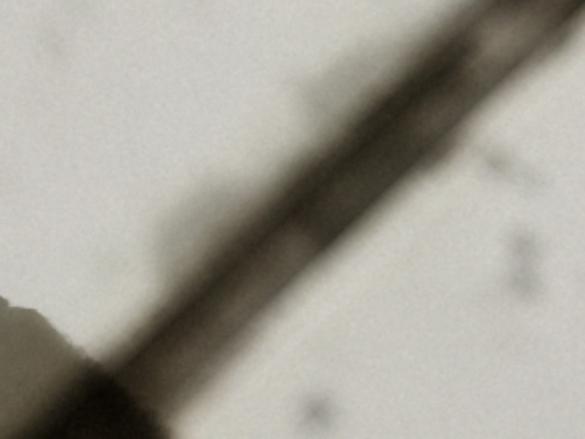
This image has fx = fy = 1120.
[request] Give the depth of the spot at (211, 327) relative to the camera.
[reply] 3.3 inches.
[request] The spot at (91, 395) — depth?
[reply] 3.2 inches.
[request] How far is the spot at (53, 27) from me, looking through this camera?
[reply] 3.6 inches.
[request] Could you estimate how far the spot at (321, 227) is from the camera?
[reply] 3.4 inches.
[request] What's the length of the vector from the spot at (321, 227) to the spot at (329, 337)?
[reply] 0.3 inches.
